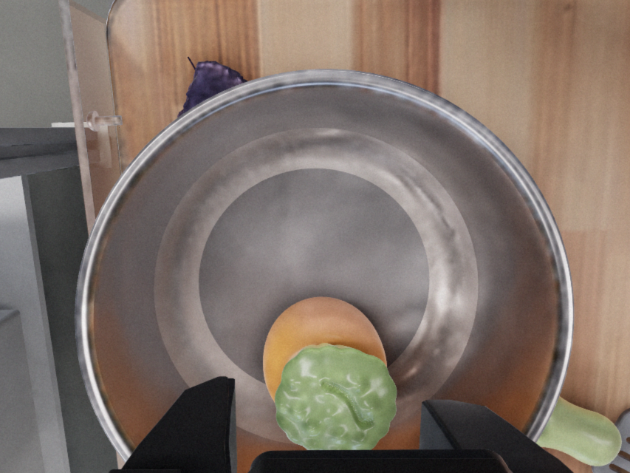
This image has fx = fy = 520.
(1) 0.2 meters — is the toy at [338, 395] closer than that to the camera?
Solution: Yes
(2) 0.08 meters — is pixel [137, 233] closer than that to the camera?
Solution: No
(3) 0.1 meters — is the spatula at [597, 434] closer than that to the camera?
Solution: No
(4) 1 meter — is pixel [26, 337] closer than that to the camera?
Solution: Yes
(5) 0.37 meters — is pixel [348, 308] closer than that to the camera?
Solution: Yes
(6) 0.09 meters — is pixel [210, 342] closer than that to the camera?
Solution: No
